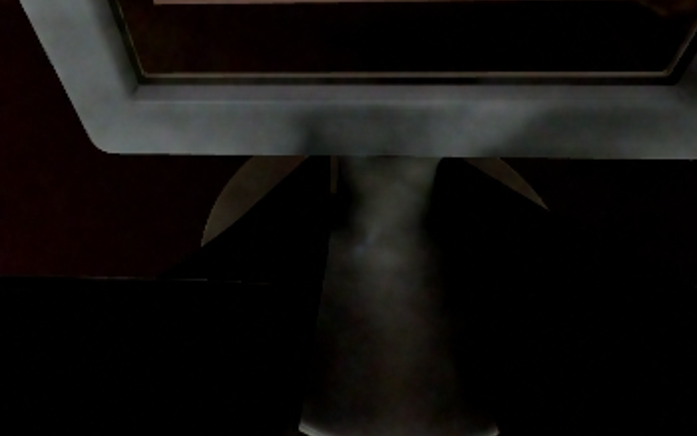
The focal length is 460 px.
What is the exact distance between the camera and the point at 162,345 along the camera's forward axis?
4.0 cm

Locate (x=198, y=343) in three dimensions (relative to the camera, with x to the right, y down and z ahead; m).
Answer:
(-0.013, 0.009, 0.040)

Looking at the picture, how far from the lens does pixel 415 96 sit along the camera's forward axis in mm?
77

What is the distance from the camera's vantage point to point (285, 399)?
71 millimetres

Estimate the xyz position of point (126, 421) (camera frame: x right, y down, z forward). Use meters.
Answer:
(-0.021, 0.017, 0.045)

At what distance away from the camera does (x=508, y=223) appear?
0.076 m

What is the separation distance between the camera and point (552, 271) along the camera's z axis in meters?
0.064

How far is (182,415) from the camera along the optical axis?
46 millimetres

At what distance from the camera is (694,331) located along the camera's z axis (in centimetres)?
4.3

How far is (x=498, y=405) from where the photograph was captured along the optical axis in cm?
8.6

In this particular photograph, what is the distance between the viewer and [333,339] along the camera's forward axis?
10.2 centimetres

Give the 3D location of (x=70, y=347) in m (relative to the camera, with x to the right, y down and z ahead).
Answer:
(-0.024, 0.010, 0.041)
